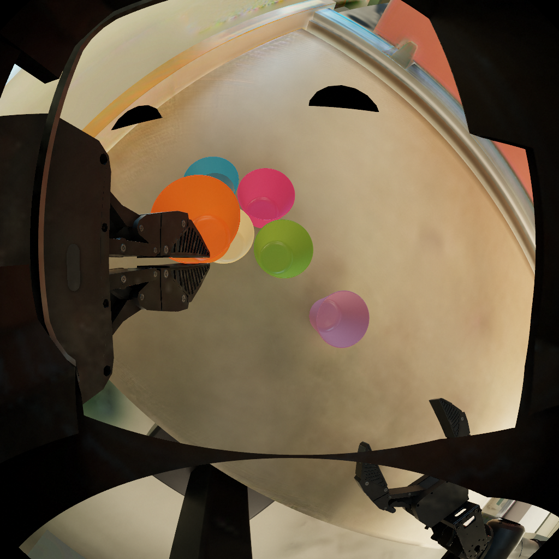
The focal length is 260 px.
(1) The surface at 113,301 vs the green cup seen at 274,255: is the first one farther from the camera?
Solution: No
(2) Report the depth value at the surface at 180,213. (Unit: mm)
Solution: 150 millimeters or so.
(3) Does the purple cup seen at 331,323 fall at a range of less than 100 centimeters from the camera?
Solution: Yes
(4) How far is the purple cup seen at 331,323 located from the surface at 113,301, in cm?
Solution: Just about 35.9 centimeters.
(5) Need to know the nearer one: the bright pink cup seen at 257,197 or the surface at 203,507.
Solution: The bright pink cup seen at 257,197 is nearer.
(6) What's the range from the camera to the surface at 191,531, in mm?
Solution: Close to 399 millimeters.
